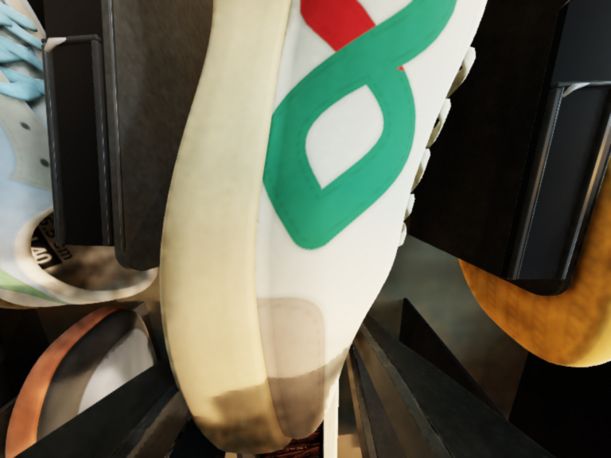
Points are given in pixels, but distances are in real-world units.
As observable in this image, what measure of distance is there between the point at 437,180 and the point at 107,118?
0.687 ft

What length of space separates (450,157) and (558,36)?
0.087 meters

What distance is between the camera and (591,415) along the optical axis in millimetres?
185

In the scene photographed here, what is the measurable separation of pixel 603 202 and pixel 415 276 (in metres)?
0.165

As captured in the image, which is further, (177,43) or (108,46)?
(177,43)

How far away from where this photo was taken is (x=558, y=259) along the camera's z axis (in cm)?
8.1

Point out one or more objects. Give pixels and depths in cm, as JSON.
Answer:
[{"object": "white sneaker", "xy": [251, 201], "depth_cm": 3.8}]

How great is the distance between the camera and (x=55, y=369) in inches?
5.42

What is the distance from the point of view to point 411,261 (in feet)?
0.719

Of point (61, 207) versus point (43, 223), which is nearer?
point (61, 207)

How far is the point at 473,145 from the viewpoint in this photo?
4.96 inches

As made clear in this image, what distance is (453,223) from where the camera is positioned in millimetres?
145

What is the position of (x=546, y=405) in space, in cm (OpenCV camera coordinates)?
(28.5, 20.8, 22.1)

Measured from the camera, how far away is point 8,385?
0.664ft

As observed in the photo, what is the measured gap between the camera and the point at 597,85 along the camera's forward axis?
0.066 metres

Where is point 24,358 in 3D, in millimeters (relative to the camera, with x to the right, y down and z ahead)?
(-372, 171, 247)

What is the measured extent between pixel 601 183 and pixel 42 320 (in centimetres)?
54.0
